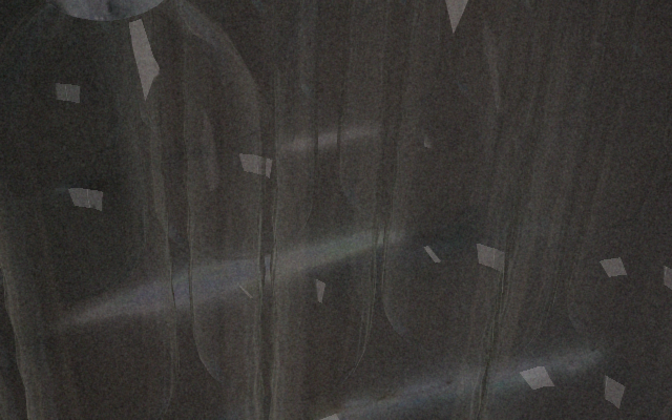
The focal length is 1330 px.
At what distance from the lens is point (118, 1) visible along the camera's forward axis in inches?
10.97

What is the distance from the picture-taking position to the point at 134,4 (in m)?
0.281

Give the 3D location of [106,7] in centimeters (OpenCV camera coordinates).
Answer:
(-4.8, -4.3, 27.9)

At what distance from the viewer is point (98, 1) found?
0.912 feet

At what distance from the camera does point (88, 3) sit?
0.913 ft

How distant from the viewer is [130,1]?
280 millimetres

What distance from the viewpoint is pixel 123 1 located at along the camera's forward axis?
0.279 m

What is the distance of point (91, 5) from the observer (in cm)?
27.9

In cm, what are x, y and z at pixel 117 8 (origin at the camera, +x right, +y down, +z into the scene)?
(-4.6, -4.2, 28.0)

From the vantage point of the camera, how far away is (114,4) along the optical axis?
27.9 centimetres

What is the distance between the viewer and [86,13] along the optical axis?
0.280 m

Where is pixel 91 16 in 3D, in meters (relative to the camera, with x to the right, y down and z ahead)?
(-0.052, -0.041, 0.281)
